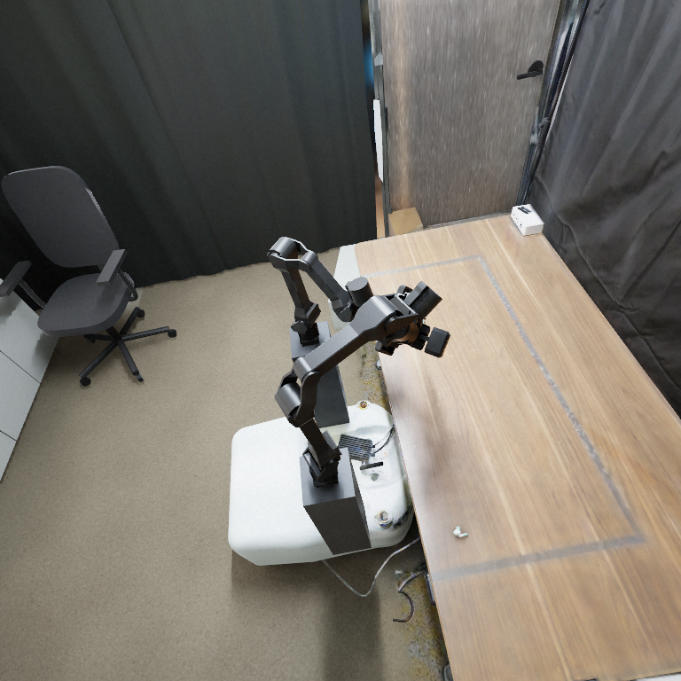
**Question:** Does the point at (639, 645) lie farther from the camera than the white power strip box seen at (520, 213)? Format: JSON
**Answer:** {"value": false}

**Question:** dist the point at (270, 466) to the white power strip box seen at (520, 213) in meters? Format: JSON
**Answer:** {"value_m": 1.44}

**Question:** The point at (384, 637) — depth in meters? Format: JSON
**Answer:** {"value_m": 1.62}

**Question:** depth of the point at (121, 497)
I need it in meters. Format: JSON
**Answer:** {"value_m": 2.15}

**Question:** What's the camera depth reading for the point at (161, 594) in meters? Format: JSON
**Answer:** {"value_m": 1.83}

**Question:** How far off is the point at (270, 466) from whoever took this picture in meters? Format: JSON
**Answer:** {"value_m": 1.73}

